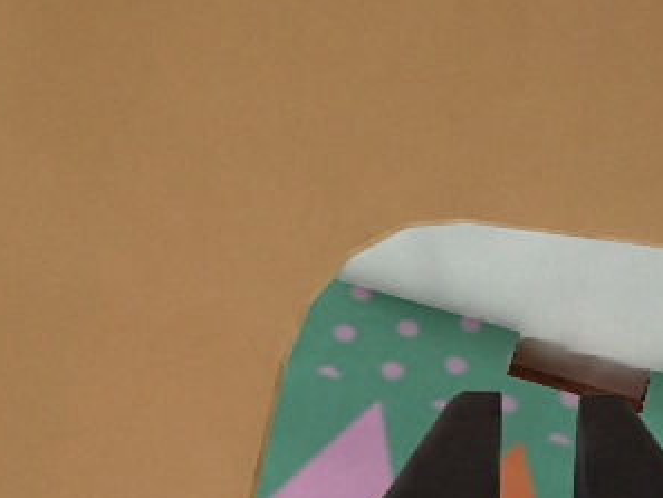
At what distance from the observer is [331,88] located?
243mm

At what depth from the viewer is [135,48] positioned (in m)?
0.253

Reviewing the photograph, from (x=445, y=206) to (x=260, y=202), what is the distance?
2.7 centimetres

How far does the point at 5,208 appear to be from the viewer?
0.829ft

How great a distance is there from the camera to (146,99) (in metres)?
0.251

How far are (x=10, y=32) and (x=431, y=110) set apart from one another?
0.067 metres

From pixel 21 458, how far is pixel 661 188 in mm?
96

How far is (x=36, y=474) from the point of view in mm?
239

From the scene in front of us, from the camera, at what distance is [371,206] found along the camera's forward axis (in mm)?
237

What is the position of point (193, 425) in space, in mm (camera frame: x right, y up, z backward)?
(-19, -24, -236)

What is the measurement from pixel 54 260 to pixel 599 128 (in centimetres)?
8.0

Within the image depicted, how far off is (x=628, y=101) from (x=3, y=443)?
0.099 m

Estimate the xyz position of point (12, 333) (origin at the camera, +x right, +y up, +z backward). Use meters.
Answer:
(-0.045, -0.012, -0.247)

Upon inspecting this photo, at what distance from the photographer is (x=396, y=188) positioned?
0.778 feet

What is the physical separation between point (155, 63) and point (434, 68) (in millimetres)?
42

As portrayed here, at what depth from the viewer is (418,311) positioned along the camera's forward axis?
0.463 m

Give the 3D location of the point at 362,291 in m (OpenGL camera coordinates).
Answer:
(0.009, -0.012, -0.467)

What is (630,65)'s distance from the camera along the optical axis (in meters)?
0.232
